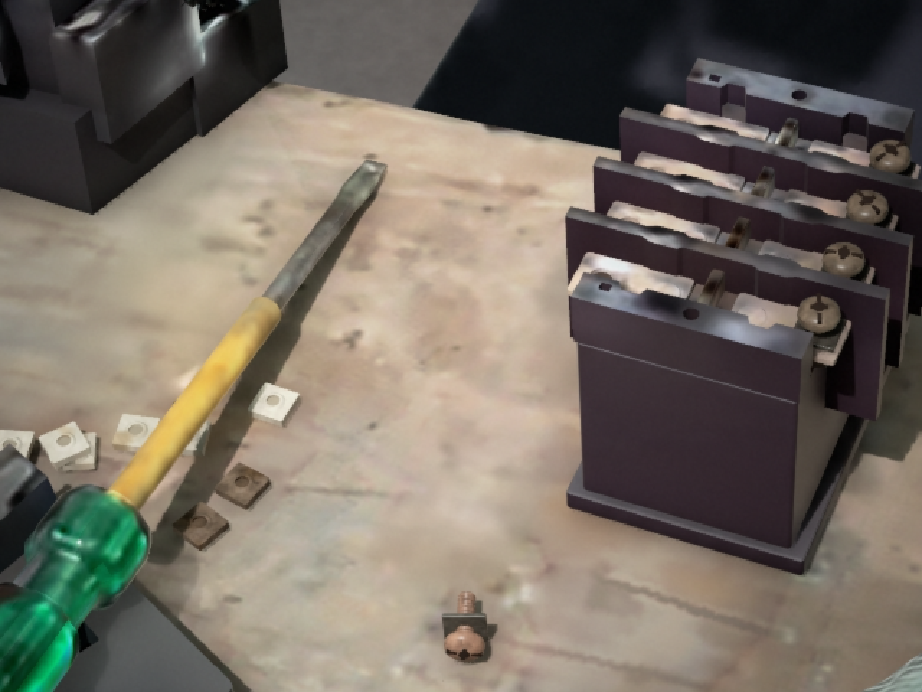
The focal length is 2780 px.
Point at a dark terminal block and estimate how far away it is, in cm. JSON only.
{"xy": [715, 338], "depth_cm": 56.6}
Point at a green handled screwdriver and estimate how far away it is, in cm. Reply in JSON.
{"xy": [78, 578], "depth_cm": 57.2}
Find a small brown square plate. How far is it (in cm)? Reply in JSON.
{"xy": [195, 524], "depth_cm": 62.8}
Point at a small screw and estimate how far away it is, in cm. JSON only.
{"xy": [460, 646], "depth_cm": 59.5}
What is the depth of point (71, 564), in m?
0.57
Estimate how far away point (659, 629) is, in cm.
60.4
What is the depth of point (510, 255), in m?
0.68
